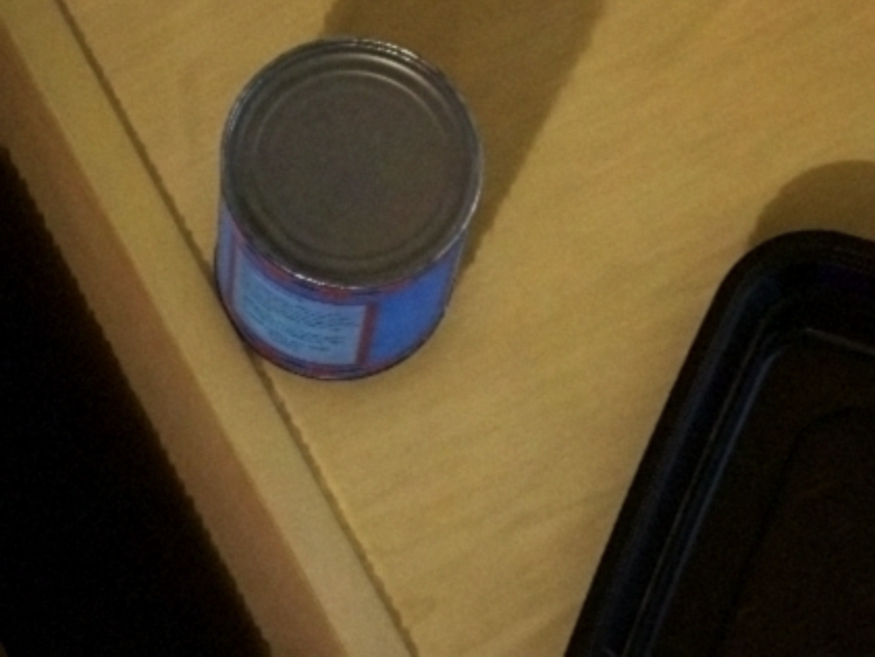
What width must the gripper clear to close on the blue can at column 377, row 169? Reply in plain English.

The blue can at column 377, row 169 is roughly 7.2 centimetres across.

